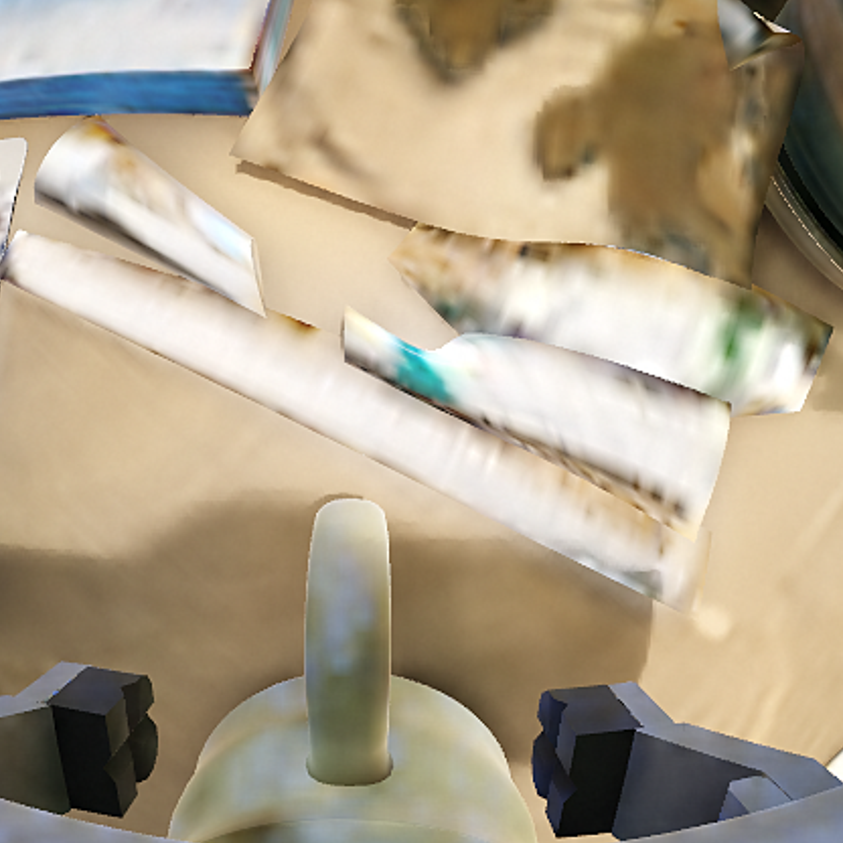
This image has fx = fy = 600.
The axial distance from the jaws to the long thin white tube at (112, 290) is three inches.
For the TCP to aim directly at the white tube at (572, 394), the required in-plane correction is two inches to the right and two inches up.
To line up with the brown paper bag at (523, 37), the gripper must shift right.
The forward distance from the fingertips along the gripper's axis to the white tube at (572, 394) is three inches.
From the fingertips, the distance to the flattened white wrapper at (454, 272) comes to five inches.
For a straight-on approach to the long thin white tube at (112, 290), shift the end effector three inches to the left and three inches up.
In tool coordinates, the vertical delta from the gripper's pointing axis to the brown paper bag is six inches up.
